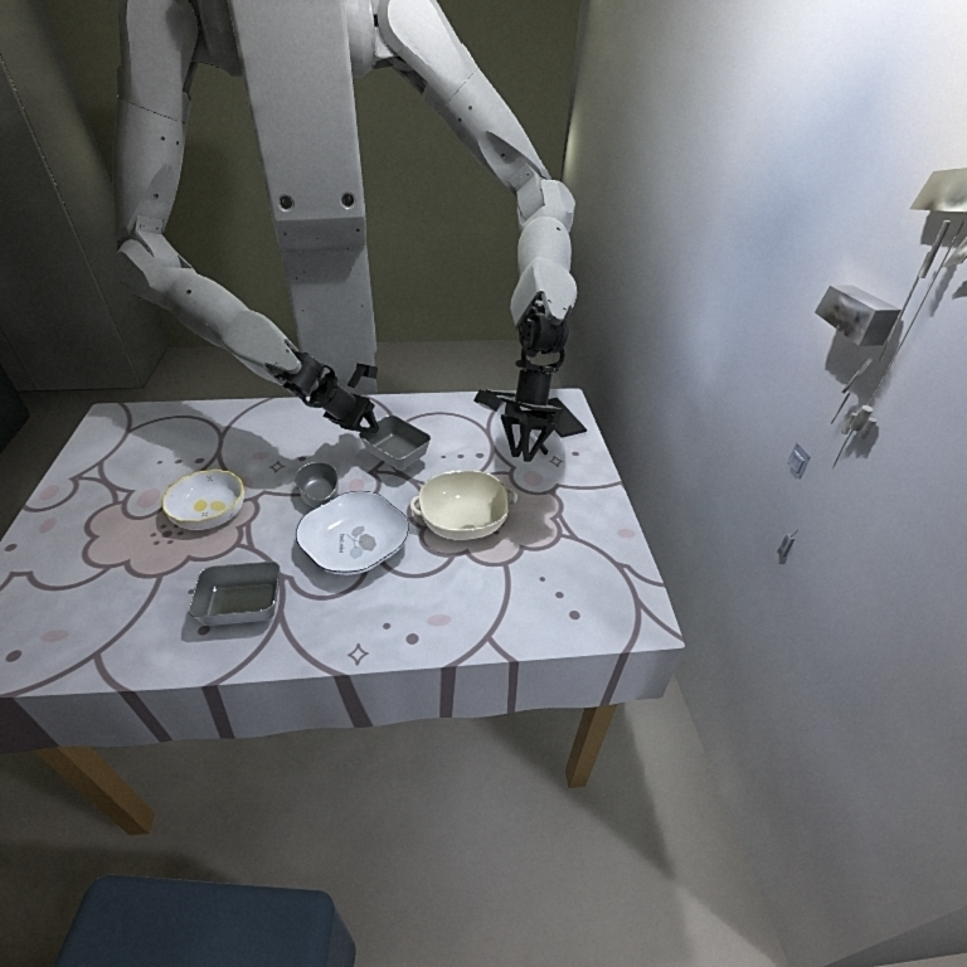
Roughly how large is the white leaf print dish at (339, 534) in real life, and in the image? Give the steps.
True span ≈ 18.5 cm
Edge pixels: (308, 557), (397, 508)
Span in the image = √((397 − 308)² + (557 − 508)²) = 102 px
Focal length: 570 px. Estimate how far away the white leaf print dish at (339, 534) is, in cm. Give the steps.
Depth = focal length × true span ÷ span in the image = 570 × 18.5 ÷ 102 = 103.4 cm
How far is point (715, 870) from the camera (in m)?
1.32
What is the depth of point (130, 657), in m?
0.87
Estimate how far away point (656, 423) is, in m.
1.73
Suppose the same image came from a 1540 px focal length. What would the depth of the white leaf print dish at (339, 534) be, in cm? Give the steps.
Depth = focal length × true span ÷ span in the image = 1540 × 18.5 ÷ 102 = 279.3 cm
